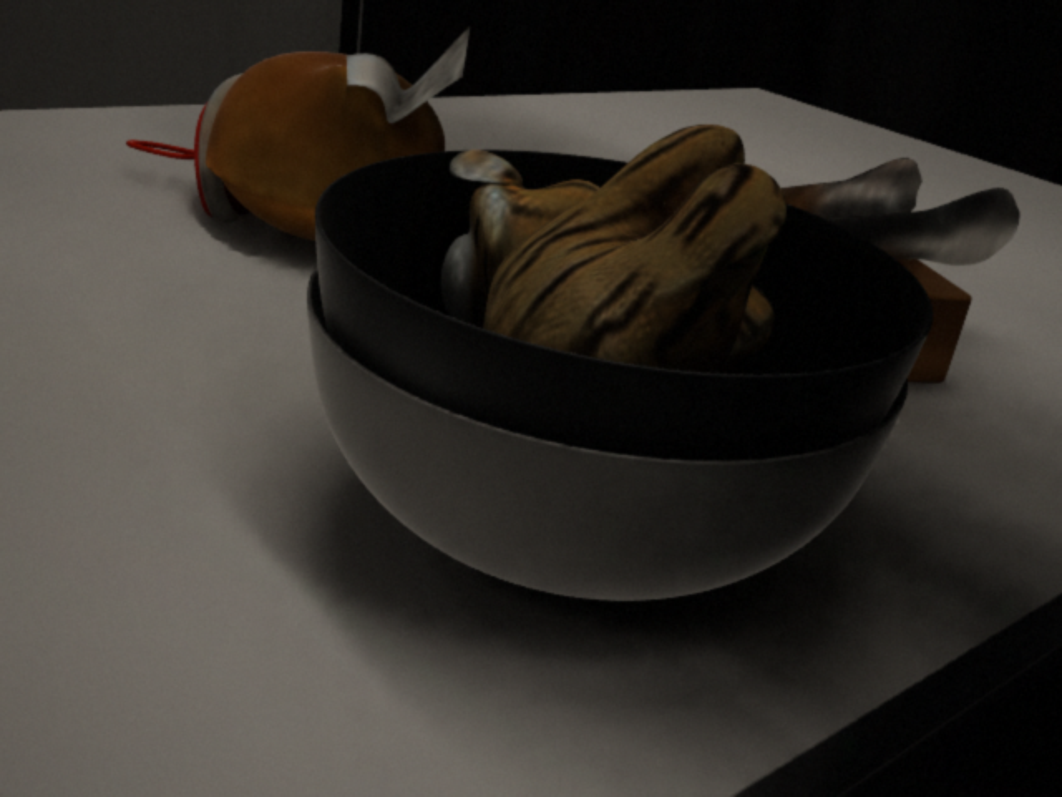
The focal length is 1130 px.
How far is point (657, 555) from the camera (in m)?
0.27
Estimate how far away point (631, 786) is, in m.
0.26
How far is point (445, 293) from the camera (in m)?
0.36
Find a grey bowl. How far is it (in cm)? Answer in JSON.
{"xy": [652, 515], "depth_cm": 26.3}
